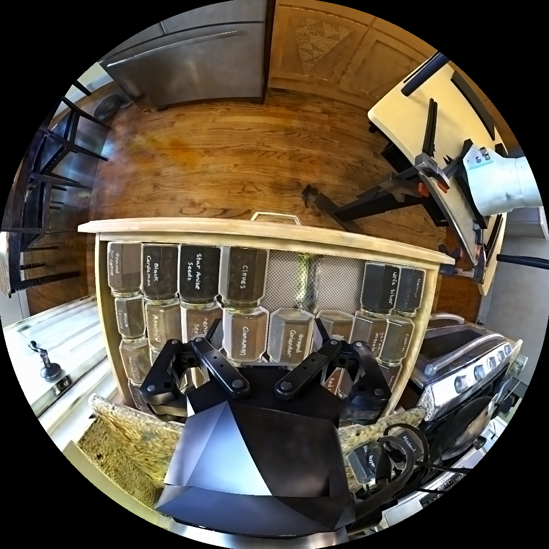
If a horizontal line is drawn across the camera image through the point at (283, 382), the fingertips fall above it.
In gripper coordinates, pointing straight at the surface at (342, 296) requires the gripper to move down.
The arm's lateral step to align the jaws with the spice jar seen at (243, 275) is 0.038 metres left.
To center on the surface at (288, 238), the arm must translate right.
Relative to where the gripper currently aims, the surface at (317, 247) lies 0.068 metres right and 0.063 metres up.
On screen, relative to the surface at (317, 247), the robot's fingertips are lower.
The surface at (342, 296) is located 0.222 metres from the end effector's fingertips.
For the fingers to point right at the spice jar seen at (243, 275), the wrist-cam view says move up.
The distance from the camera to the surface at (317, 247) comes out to 0.266 metres.
